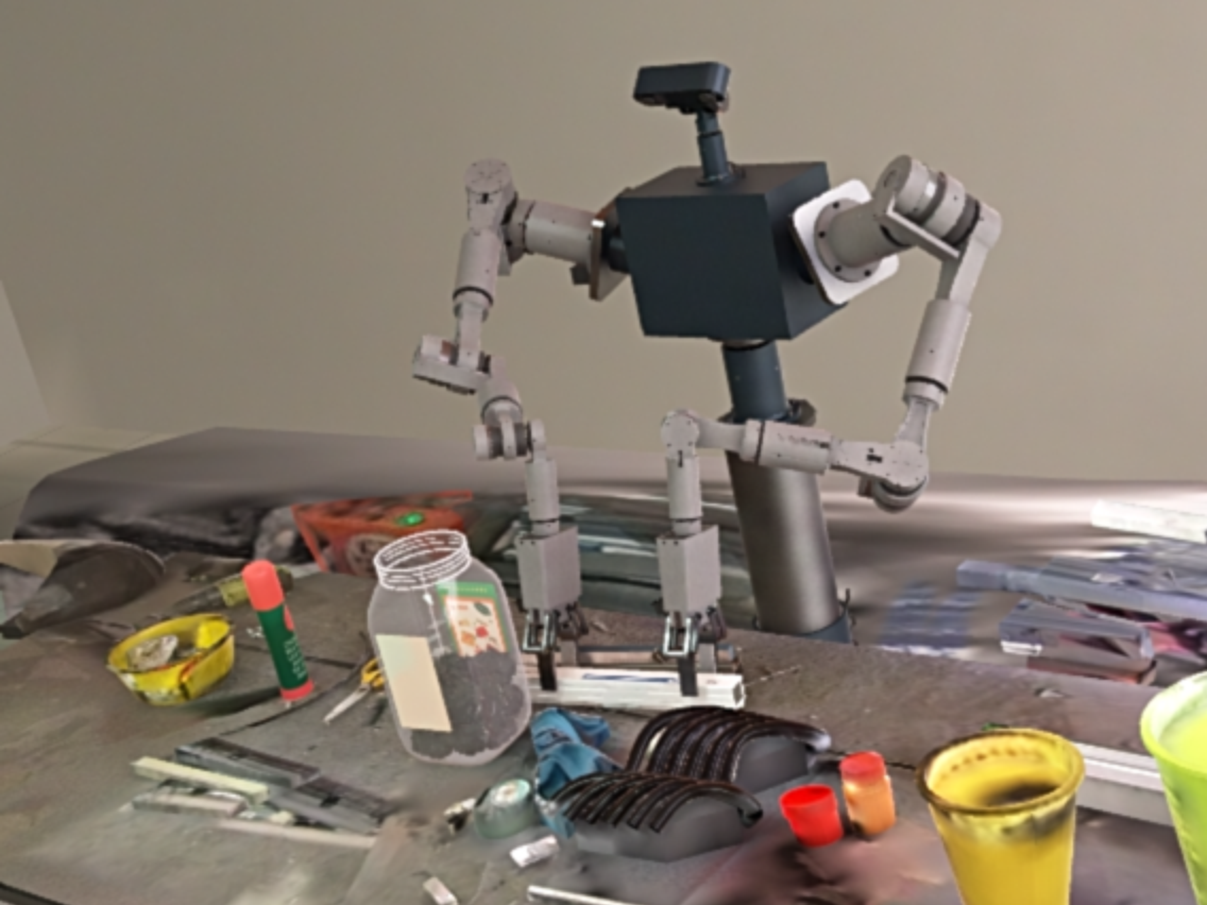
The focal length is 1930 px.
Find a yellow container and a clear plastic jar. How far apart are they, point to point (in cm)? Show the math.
Yellow container: pixel (1016, 806), depth ≈ 178.4 cm
Clear plastic jar: pixel (445, 670), depth ≈ 241.8 cm
Difference in the image plane ≈ 61.4 cm
Depth difference = 241.8 − 178.4 = 63.4 cm
Straight-line distance = √(difference in the image plane² + depth difference²) = √(61.4² + 63.4²) = 88.3 cm
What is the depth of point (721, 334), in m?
2.84
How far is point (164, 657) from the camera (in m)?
2.91
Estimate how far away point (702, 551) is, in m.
2.45
